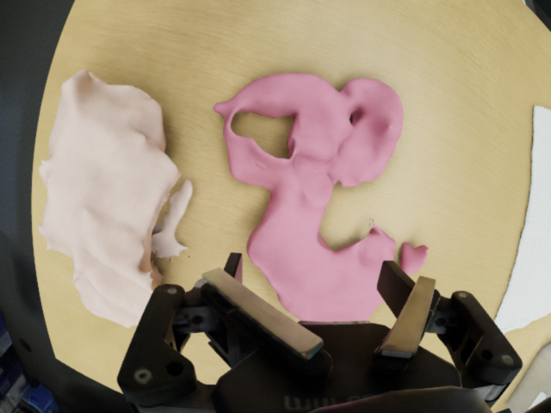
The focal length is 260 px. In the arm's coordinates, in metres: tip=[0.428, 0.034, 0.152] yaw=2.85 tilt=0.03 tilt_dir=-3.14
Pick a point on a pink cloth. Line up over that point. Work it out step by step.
Pink cloth: at (331, 158)
Going straight down, the gripper lands at: (299, 221)
Gap right in the image ≈ 0.026 m
Gap up in the image ≈ 0.062 m
Image right, in the arm's axes = (cos(yaw), sin(yaw)) = (cos(2.85), sin(2.85)) = (-0.958, 0.287)
Image up, in the arm's axes = (-sin(yaw), cos(yaw)) = (-0.287, -0.958)
Move = gap right × image right + gap up × image up = 0.026 × (-0.958, 0.287) + 0.062 × (-0.287, -0.958) = (-0.043, -0.052) m
Goal = tip + move = (0.428, 0.034) + (-0.043, -0.052) = (0.385, -0.018) m
Distance to move = √((-0.043)² + (-0.052)²) = 0.067 m
Lined up before the move (within 0.02 m)? 0.067 ≥ 0.02, so no
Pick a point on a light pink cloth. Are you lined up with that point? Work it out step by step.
Light pink cloth: at (114, 222)
Going straight down, the gripper lands at: (299, 221)
Gap right in the image ≈ -0.153 m
Gap up in the image ≈ 0.012 m
Image right, in the arm's axes = (cos(yaw), sin(yaw)) = (cos(2.85), sin(2.85)) = (-0.958, 0.287)
Image up, in the arm's axes = (-sin(yaw), cos(yaw)) = (-0.287, -0.958)
Move = gap right × image right + gap up × image up = -0.153 × (-0.958, 0.287) + 0.012 × (-0.287, -0.958) = (0.143, -0.055) m
Goal = tip + move = (0.428, 0.034) + (0.143, -0.055) = (0.571, -0.021) m
Distance to move = √(0.143² + (-0.055)²) = 0.153 m
Lined up (within 0.02 m)? 0.153 ≥ 0.02, so no
